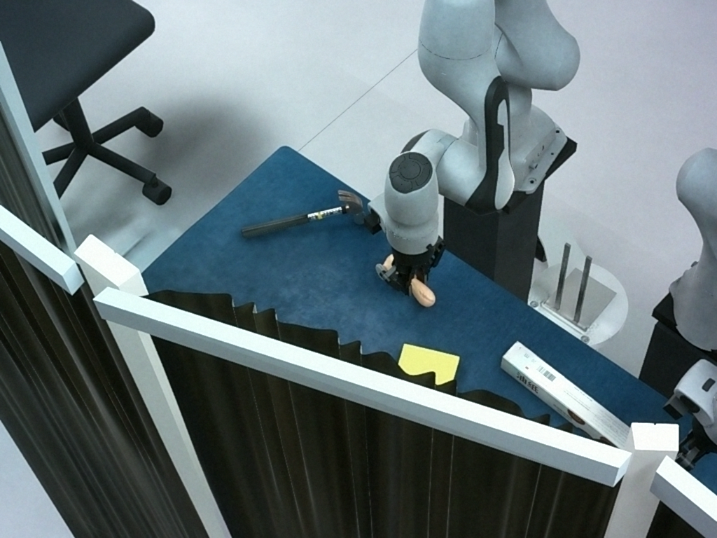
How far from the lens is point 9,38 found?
112.24 inches

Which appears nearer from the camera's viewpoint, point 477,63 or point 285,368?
point 285,368

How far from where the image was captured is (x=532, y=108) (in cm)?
231.2

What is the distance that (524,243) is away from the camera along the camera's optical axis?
8.271 ft

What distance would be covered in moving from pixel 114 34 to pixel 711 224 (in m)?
1.55

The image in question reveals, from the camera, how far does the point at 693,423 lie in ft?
5.58

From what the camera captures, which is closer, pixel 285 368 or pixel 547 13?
pixel 285 368

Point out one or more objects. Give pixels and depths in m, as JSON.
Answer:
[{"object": "long white box", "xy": [528, 370], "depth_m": 2.079}, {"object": "wooden mallet", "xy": [417, 286], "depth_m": 2.171}]

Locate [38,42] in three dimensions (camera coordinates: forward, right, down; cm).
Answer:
(283.9, -74.5, -52.7)

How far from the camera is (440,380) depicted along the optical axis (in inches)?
82.45

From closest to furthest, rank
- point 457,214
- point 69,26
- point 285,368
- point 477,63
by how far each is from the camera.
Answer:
point 285,368, point 477,63, point 457,214, point 69,26

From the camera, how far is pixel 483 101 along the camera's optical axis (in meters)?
1.82

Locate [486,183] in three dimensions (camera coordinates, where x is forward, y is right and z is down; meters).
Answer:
(1.921, 0.201, -0.134)

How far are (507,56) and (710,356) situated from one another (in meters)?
0.63

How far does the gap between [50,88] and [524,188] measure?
1.14 m

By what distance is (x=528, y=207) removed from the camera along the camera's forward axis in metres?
2.41

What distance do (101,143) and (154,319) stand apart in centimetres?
231.7

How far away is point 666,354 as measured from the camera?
220.5cm
